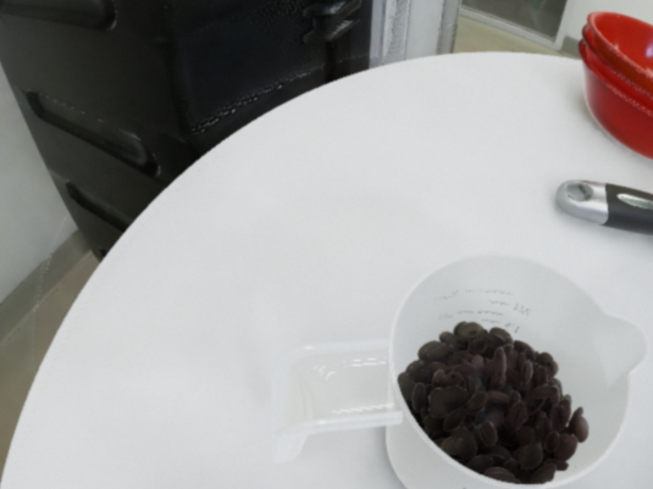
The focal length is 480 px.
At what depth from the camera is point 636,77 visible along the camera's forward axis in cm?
29.2

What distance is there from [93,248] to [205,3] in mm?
778

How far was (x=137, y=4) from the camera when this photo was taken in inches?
15.08

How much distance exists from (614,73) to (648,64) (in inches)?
5.07

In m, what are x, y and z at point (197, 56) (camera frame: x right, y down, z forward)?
(-0.120, -0.182, 0.424)

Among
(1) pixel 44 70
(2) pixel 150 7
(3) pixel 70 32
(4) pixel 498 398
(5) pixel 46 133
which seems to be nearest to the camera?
(4) pixel 498 398

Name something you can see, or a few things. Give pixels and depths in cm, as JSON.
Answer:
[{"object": "clear plastic cup", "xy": [352, 374], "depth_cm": 14.2}, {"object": "cup beans", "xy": [557, 449], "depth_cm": 13.9}, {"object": "red bowl", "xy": [606, 70], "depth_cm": 31.6}]

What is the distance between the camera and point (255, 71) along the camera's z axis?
1.659 ft

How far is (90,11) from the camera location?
1.464 feet

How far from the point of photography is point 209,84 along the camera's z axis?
45.6 centimetres

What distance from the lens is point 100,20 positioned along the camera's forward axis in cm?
44.0

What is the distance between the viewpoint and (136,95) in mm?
480

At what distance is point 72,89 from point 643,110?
63.6cm

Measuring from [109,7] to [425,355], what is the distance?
463mm

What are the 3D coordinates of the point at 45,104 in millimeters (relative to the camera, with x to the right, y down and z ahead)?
(-458, -250, 683)

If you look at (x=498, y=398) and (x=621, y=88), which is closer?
(x=498, y=398)

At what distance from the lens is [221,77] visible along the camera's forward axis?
1.529ft

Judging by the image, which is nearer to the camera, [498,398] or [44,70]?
[498,398]
